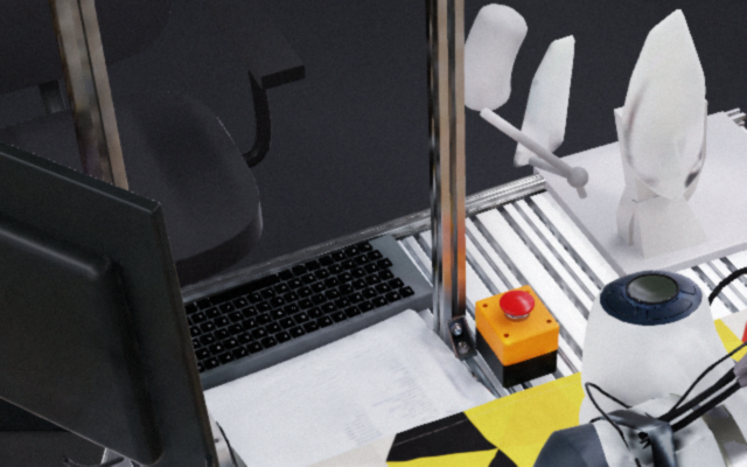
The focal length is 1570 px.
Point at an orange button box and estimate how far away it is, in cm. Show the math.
Location: (512, 346)
Opposite edges: (502, 293), (532, 380)
Apparent size = √((532 − 502)² + (380 − 293)²) = 92 px
Physical size ≈ 10.9 cm
Distance from the camera = focal length × physical size ÷ apparent size = 1570 × 10.9 ÷ 92 = 186.0 cm
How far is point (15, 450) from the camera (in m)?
1.74
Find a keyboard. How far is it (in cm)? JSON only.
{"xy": [288, 298], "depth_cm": 189.2}
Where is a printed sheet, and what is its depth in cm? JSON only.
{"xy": [389, 361], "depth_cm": 182.7}
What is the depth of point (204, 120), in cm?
264.8
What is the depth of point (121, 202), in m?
1.23
